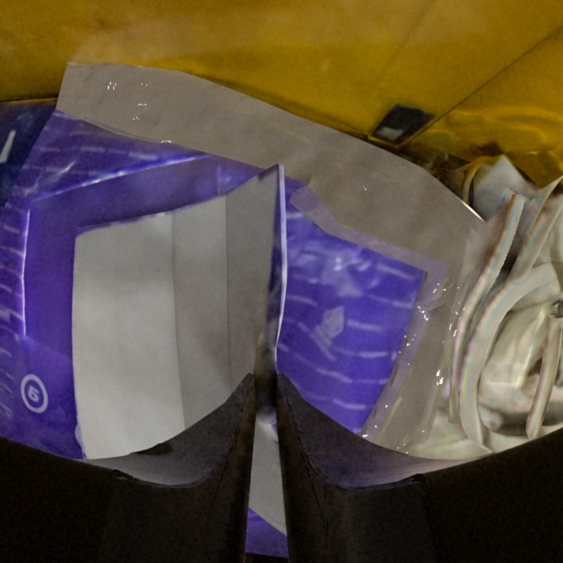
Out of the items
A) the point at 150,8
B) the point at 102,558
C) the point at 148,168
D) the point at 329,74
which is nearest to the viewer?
the point at 102,558

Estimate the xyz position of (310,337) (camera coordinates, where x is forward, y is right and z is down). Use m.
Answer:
(0.226, 0.020, 0.040)

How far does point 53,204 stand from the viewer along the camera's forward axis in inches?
9.10

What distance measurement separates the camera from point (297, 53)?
0.603 feet

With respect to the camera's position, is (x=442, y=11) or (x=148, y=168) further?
(x=148, y=168)

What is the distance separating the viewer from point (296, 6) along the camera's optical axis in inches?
5.30

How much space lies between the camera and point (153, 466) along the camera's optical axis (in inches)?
1.54

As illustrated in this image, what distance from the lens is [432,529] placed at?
12 millimetres

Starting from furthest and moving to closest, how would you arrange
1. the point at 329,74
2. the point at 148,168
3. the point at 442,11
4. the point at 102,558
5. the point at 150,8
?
the point at 148,168 → the point at 329,74 → the point at 150,8 → the point at 442,11 → the point at 102,558

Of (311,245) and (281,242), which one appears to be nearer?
(281,242)

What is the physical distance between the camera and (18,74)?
0.217 metres

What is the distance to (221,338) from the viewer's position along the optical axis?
18.5cm

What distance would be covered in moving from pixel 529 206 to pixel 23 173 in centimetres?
44.3

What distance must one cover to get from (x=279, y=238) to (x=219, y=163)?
0.368 ft

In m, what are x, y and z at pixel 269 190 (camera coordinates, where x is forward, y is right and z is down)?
(0.148, -0.005, -0.043)

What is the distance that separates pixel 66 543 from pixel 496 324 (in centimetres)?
22.4

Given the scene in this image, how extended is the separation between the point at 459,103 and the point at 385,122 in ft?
0.249

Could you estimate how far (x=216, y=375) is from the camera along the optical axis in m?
0.189

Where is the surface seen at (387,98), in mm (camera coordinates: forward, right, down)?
(218, 86, -143)

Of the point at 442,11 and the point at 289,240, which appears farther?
the point at 289,240

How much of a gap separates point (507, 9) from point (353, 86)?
5.44 inches

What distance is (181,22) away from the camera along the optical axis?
0.157 m

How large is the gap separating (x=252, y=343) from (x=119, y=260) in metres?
0.133
